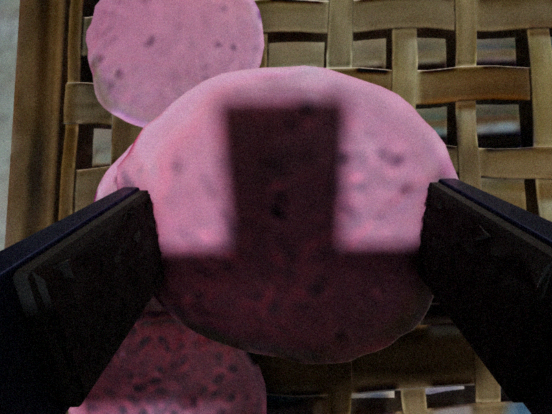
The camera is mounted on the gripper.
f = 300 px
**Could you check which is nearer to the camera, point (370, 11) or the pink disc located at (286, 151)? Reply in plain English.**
The pink disc located at (286, 151), it seems.

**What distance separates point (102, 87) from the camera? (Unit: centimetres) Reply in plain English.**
Maybe 13.6 centimetres.

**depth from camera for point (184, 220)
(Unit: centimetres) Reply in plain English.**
The camera is 7.6 centimetres from point (184, 220).

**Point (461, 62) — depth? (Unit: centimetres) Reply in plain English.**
It's about 14.5 centimetres away.

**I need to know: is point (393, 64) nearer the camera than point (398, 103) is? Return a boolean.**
false

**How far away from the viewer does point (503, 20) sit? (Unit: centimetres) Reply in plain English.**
14.5 centimetres or so.

